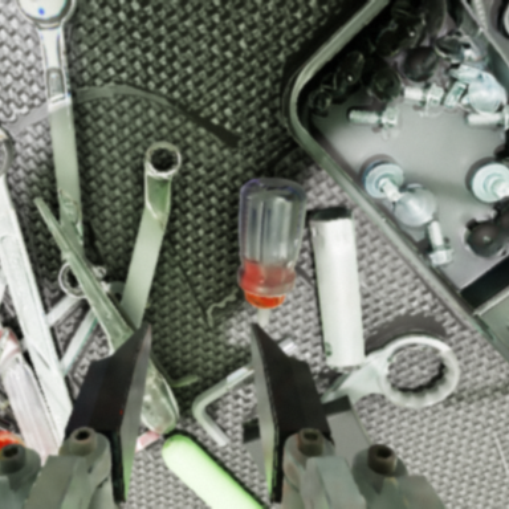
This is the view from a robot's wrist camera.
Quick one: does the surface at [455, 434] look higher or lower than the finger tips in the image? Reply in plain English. The surface at [455, 434] is lower in the image.
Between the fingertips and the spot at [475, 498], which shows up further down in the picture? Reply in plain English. The spot at [475, 498] is further down in the picture.
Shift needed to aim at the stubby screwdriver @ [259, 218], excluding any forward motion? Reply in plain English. The offset is 0.9 inches right and 1.0 inches up.
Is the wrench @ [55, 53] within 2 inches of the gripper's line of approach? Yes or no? No
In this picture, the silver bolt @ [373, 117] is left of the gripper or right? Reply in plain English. Should be right.
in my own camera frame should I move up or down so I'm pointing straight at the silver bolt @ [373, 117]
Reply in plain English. I'd say up.
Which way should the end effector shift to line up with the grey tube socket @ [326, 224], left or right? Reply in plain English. Right, that's it.
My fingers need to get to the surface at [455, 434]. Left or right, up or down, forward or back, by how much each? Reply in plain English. Estimate: 5.0 inches right, 3.7 inches down and 2.4 inches forward.
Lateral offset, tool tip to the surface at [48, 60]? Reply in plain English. Around 2.3 inches left.
